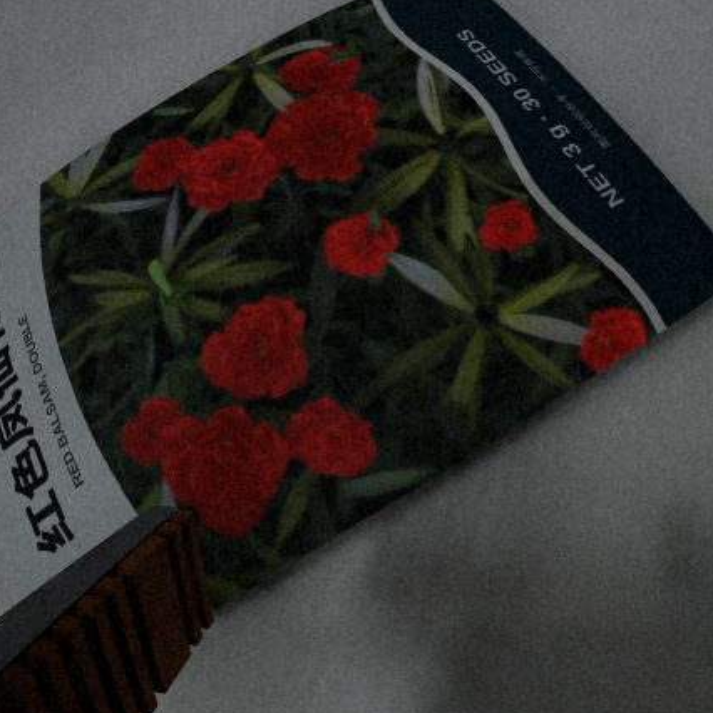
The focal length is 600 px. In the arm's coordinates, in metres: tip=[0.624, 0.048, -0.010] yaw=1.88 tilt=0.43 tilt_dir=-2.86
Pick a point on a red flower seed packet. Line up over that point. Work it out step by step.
Red flower seed packet: pixel (297, 210)
Spot straight below the gripper: (467, 560)
Offset right in the image ≈ -0.035 m
Offset up in the image ≈ 0.070 m
Image right, in the arm's axes = (cos(yaw), sin(yaw)) = (cos(1.88), sin(1.88)) = (-0.304, 0.953)
Image up, in the arm's axes = (-sin(yaw), cos(yaw)) = (-0.953, -0.304)
Move = offset right × image right + offset up × image up = -0.035 × (-0.304, 0.953) + 0.070 × (-0.953, -0.304) = (-0.056, -0.055) m
New position = tip + move = (0.624, 0.048) + (-0.056, -0.055) = (0.568, -0.007) m
Length of the move = √((-0.056)² + (-0.055)²) = 0.078 m
Lined up before the move (within 0.02 m)? 0.078 ≥ 0.02, so no
